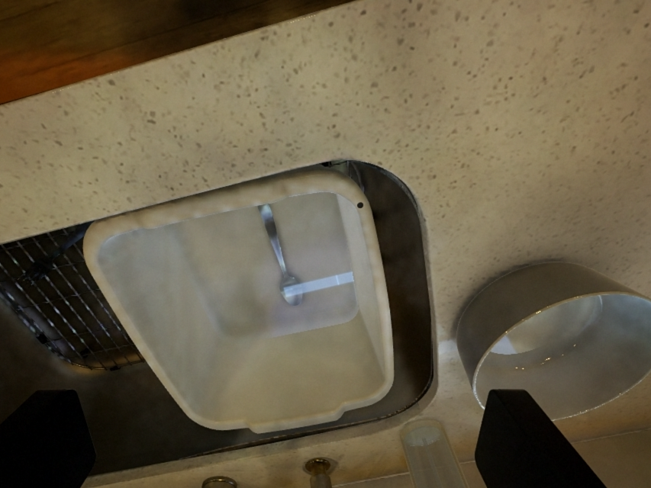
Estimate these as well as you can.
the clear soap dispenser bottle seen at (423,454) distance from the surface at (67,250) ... 63.5 cm
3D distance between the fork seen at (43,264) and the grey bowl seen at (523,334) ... 70.9 cm
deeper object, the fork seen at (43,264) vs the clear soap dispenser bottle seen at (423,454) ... the fork
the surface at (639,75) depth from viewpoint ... 26.3 cm
